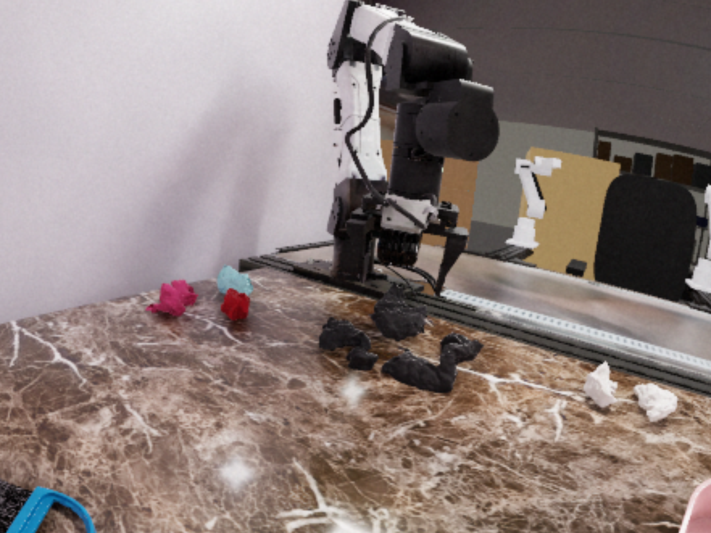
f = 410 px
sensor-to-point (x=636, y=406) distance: 30.3cm
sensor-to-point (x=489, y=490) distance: 20.8cm
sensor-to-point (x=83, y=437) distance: 20.4cm
